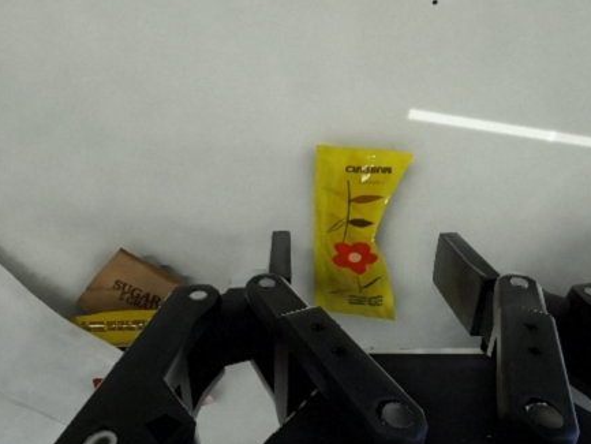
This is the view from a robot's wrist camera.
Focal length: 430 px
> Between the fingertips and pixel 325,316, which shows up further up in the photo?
In the photo, the fingertips appear further up.
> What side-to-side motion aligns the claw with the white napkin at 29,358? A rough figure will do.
Left by 15 centimetres.
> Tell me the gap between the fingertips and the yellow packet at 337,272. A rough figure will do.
2 centimetres.
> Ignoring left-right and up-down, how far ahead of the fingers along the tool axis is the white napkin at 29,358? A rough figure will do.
1 centimetre.
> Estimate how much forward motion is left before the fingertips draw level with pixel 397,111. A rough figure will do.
2 centimetres.
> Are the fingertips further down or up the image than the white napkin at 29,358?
In the image, the fingertips appear further up.
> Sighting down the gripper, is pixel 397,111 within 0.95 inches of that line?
No.
